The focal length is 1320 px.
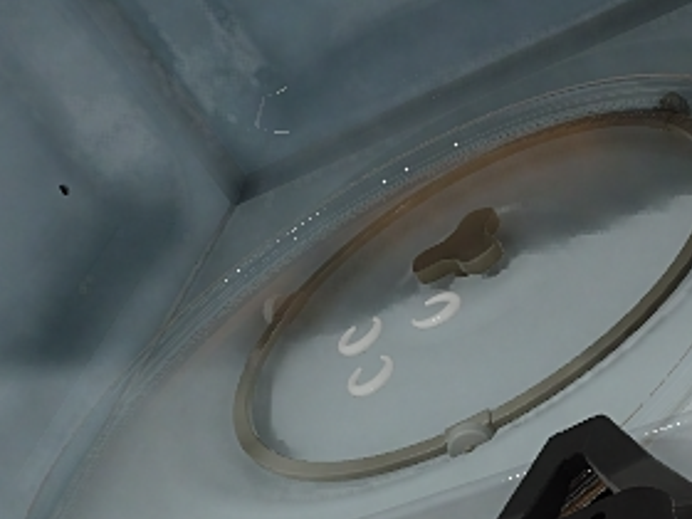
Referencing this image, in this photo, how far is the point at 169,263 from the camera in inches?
21.35

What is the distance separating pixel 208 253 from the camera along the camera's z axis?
0.565 meters

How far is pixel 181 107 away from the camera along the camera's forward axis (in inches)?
22.99

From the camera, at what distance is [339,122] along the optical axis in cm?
57.2

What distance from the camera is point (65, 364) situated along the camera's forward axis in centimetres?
48.5

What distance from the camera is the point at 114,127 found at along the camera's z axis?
0.561 m
